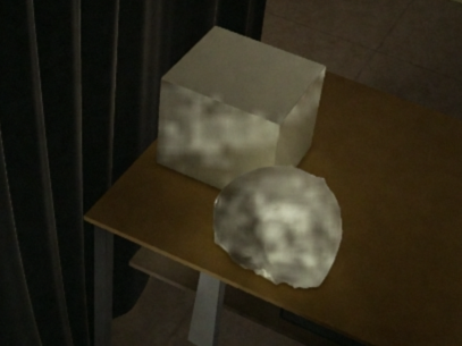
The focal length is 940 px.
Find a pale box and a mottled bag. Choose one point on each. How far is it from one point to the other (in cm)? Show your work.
Pale box: pixel (206, 116), depth: about 190.6 cm
Mottled bag: pixel (305, 231), depth: about 172.9 cm
Gap across the image: about 29.2 cm
Depth gap = 190.6 - 172.9 = 17.7 cm
Straight-line distance = sqrt(gap across the image^2 + depth gap^2) = sqrt(29.2^2 + 17.7^2) = 34.1 cm
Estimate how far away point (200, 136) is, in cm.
194.4
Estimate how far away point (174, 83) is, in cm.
189.7
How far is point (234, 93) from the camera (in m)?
1.894
